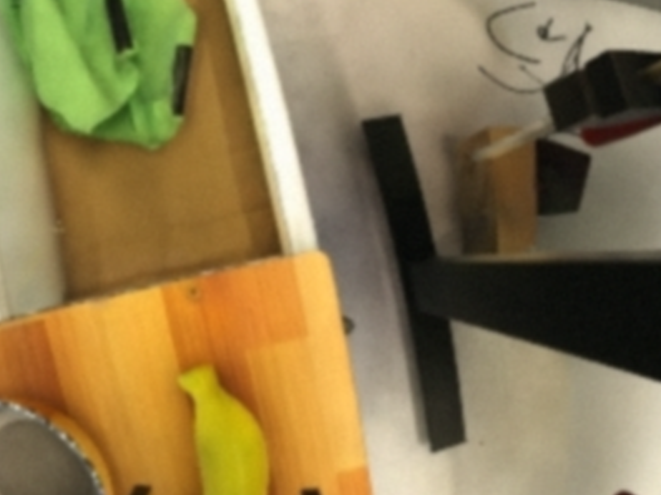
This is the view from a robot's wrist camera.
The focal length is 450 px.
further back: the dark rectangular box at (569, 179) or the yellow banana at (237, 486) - The dark rectangular box
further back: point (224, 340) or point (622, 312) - Point (622, 312)
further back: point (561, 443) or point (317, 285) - Point (561, 443)
